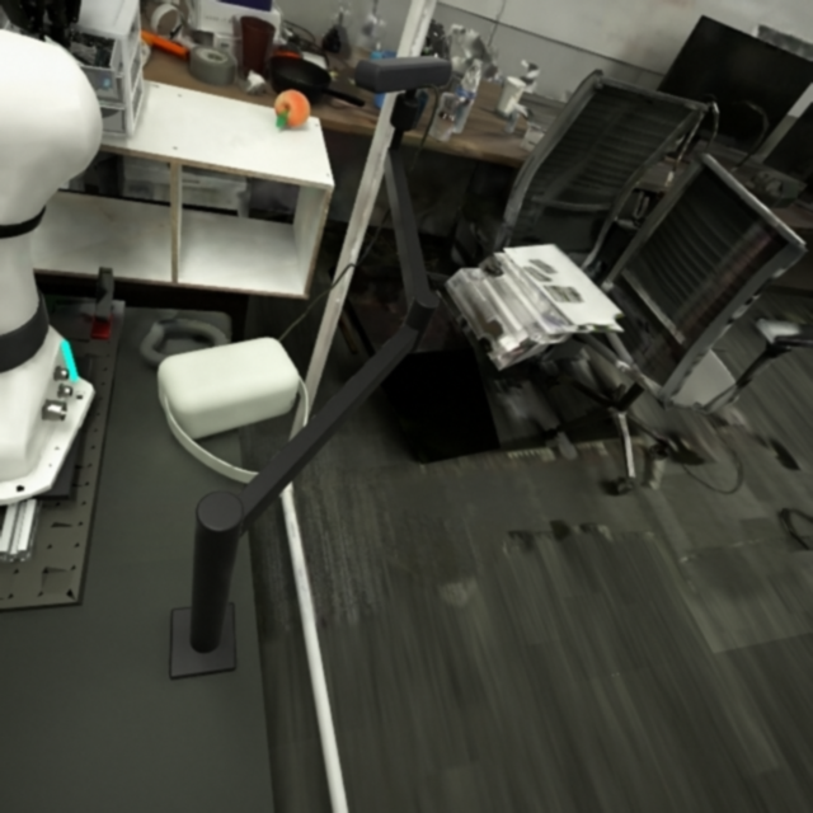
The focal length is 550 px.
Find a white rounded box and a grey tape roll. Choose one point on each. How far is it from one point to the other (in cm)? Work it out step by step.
White rounded box: at (201, 402), depth ≈ 67.6 cm
Grey tape roll: at (217, 69), depth ≈ 141.0 cm
Difference in the image plane ≈ 88.5 cm
Depth difference = 141.0 − 67.6 = 73.4 cm
Distance = √(difference in the image plane² + depth difference²) = √(88.5² + 73.4²) = 115.0 cm
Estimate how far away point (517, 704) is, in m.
1.435
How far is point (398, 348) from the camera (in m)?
0.583
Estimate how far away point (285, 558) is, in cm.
149.3
